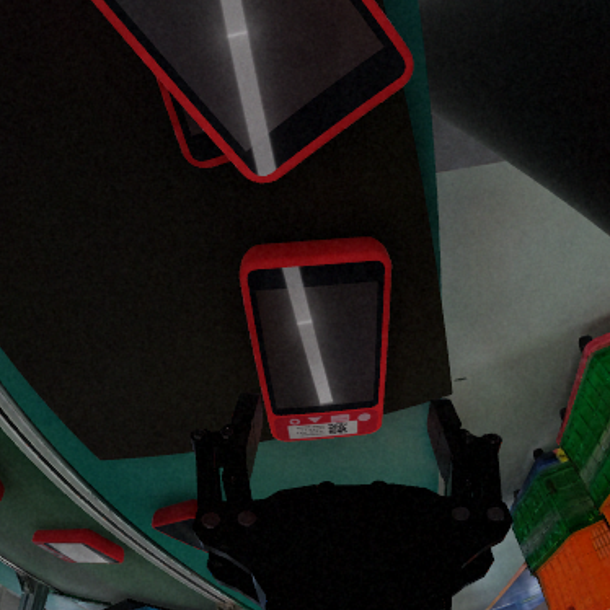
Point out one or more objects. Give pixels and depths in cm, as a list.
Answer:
- terminal [338,282]: 16.8 cm

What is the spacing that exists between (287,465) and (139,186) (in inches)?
8.88

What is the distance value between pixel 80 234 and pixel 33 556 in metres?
0.663

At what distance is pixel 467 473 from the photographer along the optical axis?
12.6cm

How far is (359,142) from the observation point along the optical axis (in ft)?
0.507

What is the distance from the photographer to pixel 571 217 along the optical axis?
3.308ft

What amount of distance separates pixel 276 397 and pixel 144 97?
0.495ft

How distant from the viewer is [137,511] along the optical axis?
14.00 inches

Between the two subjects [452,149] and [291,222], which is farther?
[452,149]

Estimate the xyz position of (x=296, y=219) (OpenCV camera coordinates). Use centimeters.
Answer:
(-0.4, -3.6, 17.4)

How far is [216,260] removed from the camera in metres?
0.184

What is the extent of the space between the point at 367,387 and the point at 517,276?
3.591 feet

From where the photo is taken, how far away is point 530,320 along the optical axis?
1.228 meters

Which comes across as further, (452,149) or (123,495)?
(452,149)

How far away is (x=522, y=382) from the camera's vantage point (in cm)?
141.5

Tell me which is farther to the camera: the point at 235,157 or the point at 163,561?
the point at 163,561

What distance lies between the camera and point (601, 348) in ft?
3.778

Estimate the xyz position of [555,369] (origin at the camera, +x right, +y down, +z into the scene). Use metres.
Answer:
(0.946, 0.282, 1.394)
